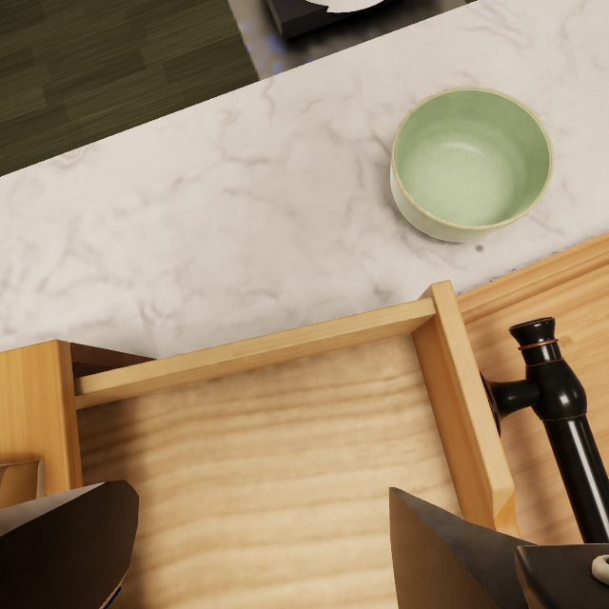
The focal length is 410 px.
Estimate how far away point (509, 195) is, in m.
0.338
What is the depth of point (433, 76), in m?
0.380
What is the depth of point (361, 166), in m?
0.366
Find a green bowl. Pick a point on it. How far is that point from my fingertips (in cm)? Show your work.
Where the fingertips would meet: pixel (265, 524), depth ≈ 9.5 cm
Green bowl: pixel (473, 154), depth ≈ 35.4 cm
Forward = object depth − fingertip depth = 35.4 − 9.5 = 25.9 cm
Right of the fingertips ≈ 15.3 cm
Down from the fingertips ≈ -17.9 cm
Total distance = √(forward² + right² + down²) = √(25.9² + 15.3² + (-17.9)²) = 35.0 cm
